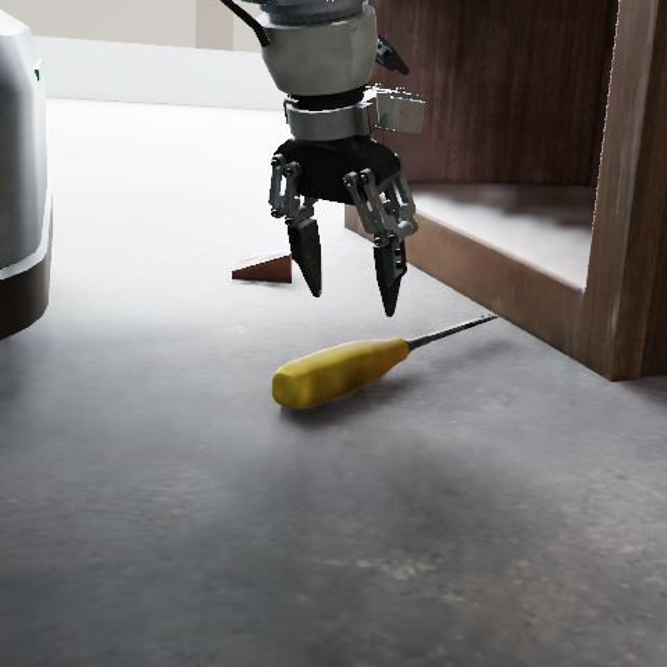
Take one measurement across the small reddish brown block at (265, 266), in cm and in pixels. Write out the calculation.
True span ≈ 6.0 cm
Opposite edges: (235, 266), (291, 266)
Span in pixels = 291 − 235 = 56 px
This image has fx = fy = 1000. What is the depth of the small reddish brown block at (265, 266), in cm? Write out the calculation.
Distance = focal length × true span ÷ span in pixels = 1000 × 6.0 ÷ 56 = 107.1 cm
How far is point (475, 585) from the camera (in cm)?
49.9
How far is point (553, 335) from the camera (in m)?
0.910
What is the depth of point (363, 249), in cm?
124.9
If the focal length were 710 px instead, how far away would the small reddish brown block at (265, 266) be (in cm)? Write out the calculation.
Distance = focal length × true span ÷ span in pixels = 710 × 6.0 ÷ 56 = 76.1 cm
